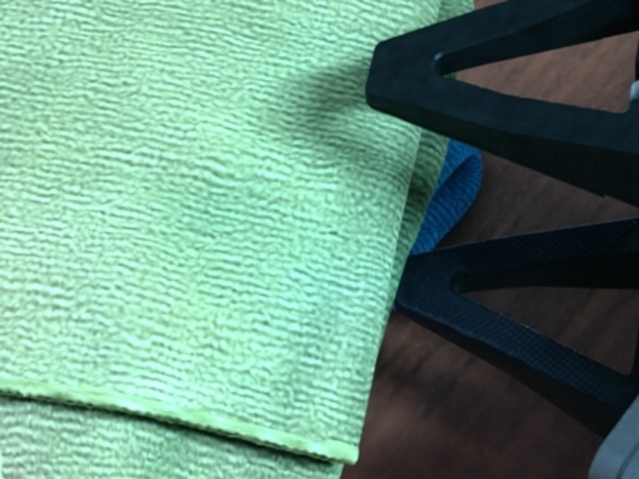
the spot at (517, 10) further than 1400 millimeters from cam no
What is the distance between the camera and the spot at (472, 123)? about 547 millimeters
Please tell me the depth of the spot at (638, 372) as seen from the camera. about 606 millimeters
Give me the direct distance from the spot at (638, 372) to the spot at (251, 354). about 98 millimeters
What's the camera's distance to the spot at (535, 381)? about 612 millimeters
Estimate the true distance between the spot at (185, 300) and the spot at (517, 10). about 98 millimeters
